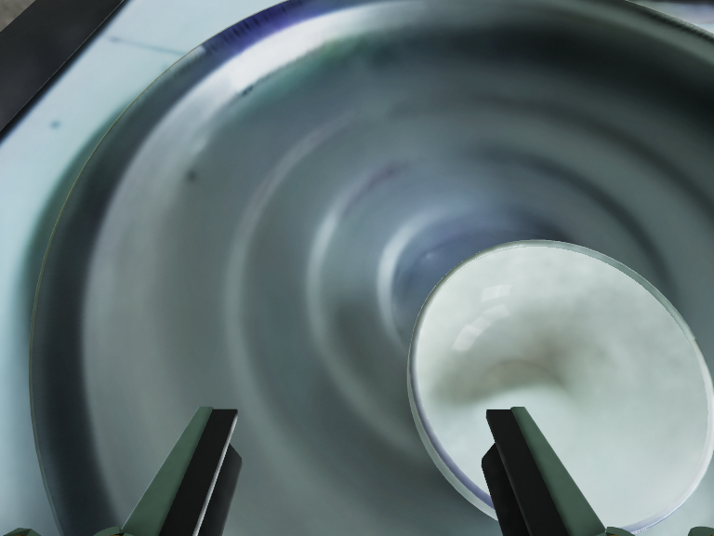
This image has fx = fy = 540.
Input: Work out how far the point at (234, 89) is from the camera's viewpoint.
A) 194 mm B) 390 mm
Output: B
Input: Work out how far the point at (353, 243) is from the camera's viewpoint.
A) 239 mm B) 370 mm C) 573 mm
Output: B
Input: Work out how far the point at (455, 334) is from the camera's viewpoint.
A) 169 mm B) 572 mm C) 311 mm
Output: C
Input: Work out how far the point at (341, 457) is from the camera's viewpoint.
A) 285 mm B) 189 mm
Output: A
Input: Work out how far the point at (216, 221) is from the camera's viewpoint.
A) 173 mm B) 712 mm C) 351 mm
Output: C
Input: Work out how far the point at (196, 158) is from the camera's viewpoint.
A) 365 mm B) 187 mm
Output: A
